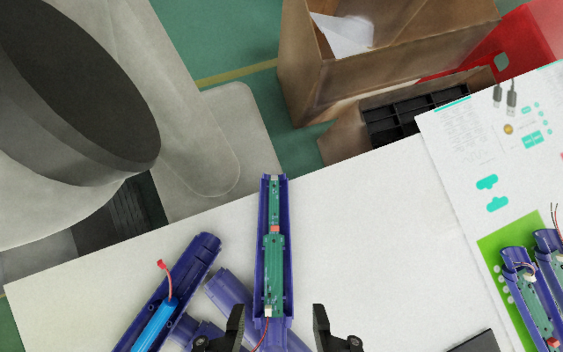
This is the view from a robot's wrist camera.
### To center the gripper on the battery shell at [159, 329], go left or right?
Hmm, left.

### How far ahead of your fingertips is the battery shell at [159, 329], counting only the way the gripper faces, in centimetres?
The battery shell at [159, 329]: 4.5 centimetres.

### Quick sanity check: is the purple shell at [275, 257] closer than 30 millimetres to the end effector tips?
No.

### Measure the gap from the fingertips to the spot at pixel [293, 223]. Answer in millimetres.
92 millimetres in a straight line.

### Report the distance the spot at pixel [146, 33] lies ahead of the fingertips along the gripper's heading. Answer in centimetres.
14.2 centimetres along the approach axis.

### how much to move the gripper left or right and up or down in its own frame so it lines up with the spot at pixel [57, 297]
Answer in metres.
It's 0.222 metres left and 0.019 metres down.

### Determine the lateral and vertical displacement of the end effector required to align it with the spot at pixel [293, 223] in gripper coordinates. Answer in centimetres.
You'd move 1.6 centimetres right and 4.8 centimetres up.

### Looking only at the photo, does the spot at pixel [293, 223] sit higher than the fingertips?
Yes.

